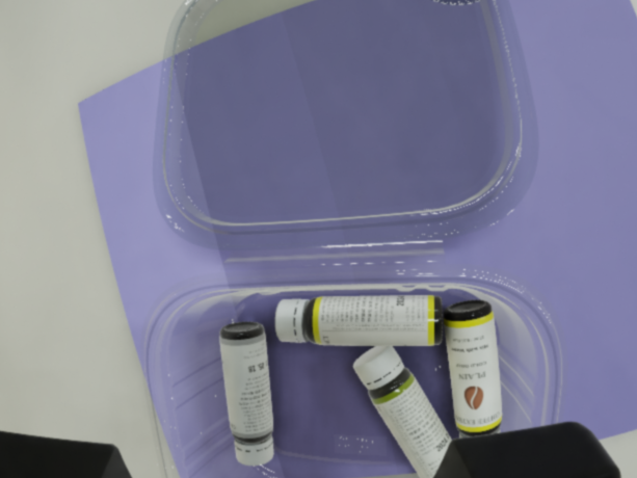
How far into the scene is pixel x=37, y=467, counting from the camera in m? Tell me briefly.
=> Maybe 0.038 metres.
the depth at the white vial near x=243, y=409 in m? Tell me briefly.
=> I'd say 0.224 metres.
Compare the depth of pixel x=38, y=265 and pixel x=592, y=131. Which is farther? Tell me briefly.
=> Pixel x=38, y=265 sits farther back.
